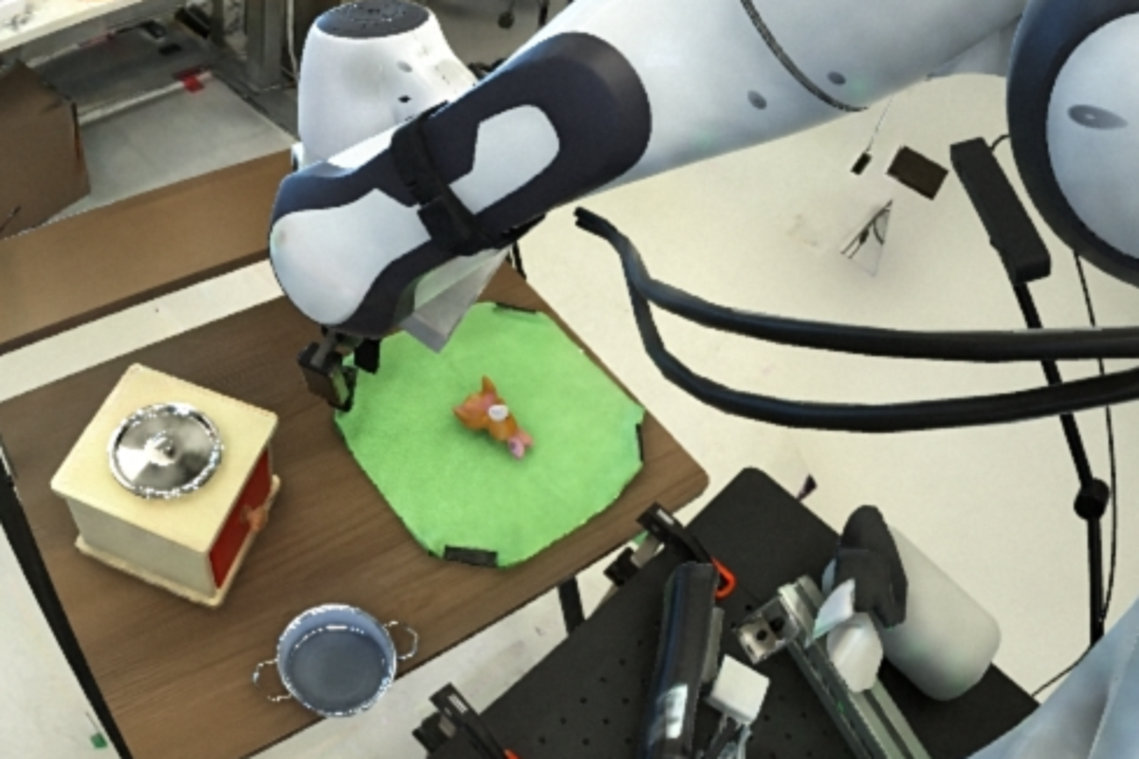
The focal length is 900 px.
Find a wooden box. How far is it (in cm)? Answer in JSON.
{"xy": [203, 525], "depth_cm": 67.0}
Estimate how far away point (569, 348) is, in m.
1.019
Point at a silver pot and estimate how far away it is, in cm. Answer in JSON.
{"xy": [310, 650], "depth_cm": 72.2}
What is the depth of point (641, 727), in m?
0.678
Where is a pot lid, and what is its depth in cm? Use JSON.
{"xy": [150, 443], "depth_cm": 70.5}
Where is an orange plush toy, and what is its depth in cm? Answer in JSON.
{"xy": [480, 410], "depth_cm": 90.2}
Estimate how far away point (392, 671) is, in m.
0.695
